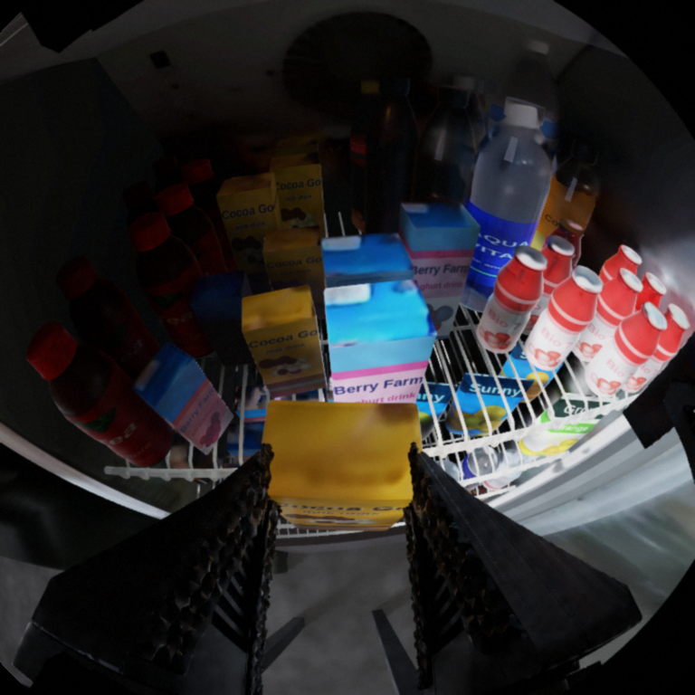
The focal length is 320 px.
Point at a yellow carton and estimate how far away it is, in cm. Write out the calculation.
Position in the image: (298, 349)
Endpoints: (249, 349), (319, 335)
Size in the image = √((319 - 249)² + (349 - 335)²) = 71 px
True size ≈ 4.5 cm
Distance = focal length · true size / size in the image = 320 · 4.5 / 71 = 20.3 cm
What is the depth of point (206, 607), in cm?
3.8
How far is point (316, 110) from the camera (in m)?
0.312
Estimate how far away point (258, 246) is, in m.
0.276
